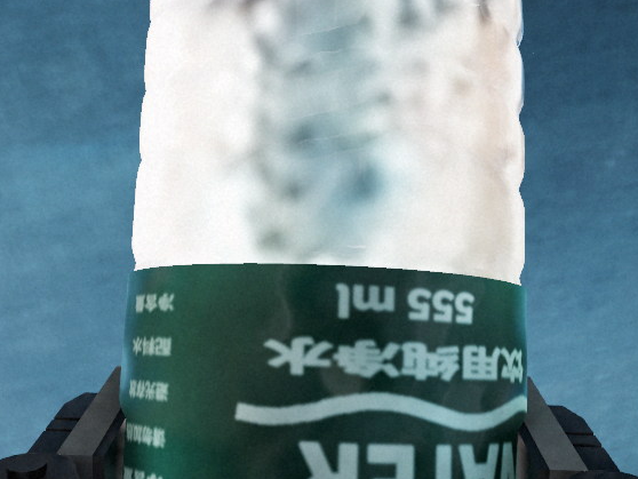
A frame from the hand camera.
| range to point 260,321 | 0.114 m |
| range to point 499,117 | 0.129 m |
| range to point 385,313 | 0.114 m |
